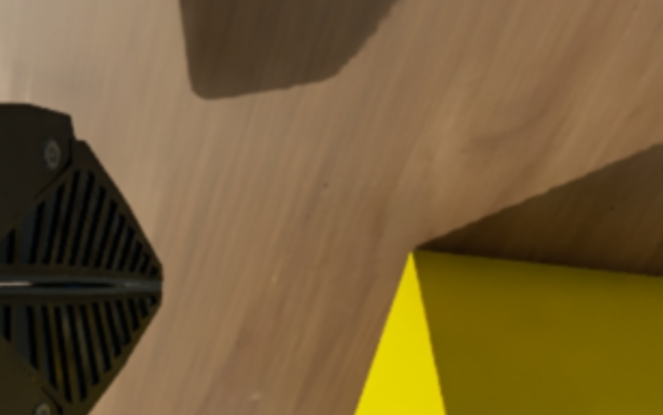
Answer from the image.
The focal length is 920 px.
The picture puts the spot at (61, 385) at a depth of 16.9 centimetres.
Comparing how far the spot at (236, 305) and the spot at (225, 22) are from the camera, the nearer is the spot at (225, 22).
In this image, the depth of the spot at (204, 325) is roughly 29.4 centimetres.
